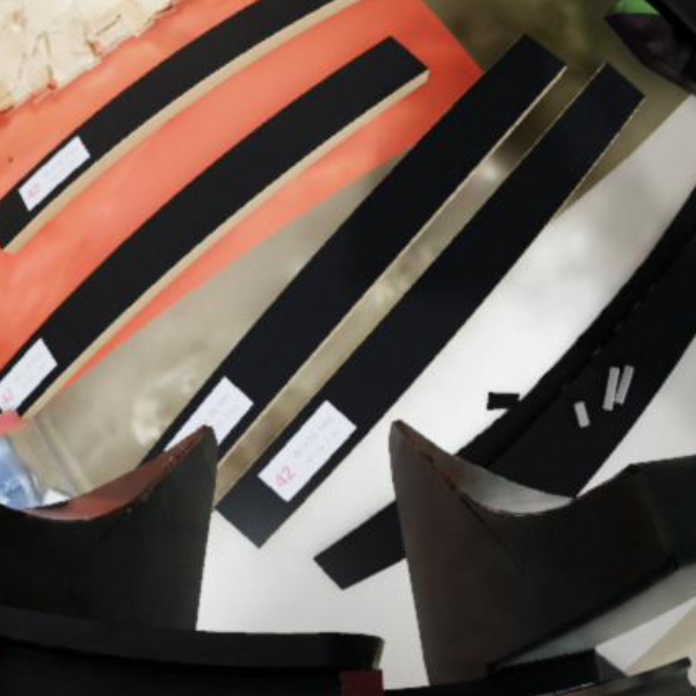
How far is the black wooden slat located at (469, 270) from where the picture was taken (mm)?
295 mm.
What's the distance from my viewpoint to the black edging strip located at (544, 450) (mm)?
292 mm.
Looking at this photo, what's the depth of the point at (495, 482) (mm)?
90 mm.
how far between the point at (41, 90) and the point at (85, 138)
(Unit: mm)
87 mm.
the point at (85, 138) vs the point at (517, 638), which is further away
The point at (85, 138).
what depth is the point at (513, 67) at
(Unit: mm)
301 mm.
